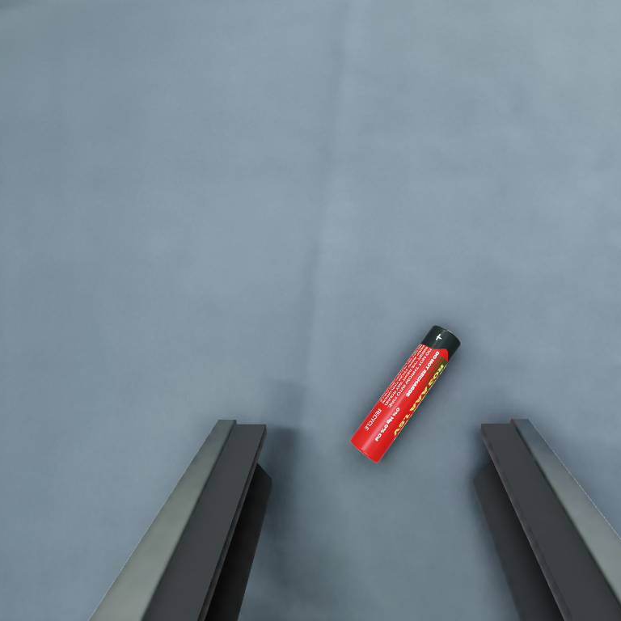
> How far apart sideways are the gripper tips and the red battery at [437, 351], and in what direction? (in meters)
0.019m right
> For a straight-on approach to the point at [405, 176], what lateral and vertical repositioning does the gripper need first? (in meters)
0.014m right / 0.064m up
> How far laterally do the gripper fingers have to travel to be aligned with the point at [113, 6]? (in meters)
0.133m left
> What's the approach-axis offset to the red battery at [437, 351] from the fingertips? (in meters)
~0.020m
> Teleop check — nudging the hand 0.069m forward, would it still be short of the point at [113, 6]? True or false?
true
